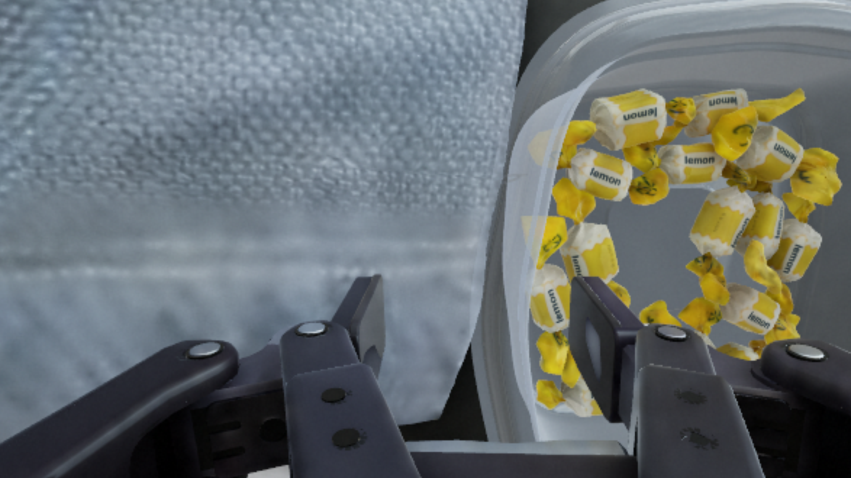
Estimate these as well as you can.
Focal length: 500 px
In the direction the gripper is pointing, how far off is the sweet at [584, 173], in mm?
about 37 mm
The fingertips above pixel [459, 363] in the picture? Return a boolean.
true
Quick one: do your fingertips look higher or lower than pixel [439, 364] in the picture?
higher
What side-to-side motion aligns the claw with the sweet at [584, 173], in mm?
39 mm to the right
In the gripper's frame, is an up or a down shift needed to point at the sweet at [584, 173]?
up
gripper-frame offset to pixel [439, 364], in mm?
11 mm to the left, 34 mm down and 31 mm forward
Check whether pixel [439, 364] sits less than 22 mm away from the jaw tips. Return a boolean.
false
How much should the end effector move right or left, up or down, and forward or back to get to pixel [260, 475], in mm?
73 mm to the left, 70 mm down and 19 mm forward
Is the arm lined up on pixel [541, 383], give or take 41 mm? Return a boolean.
false
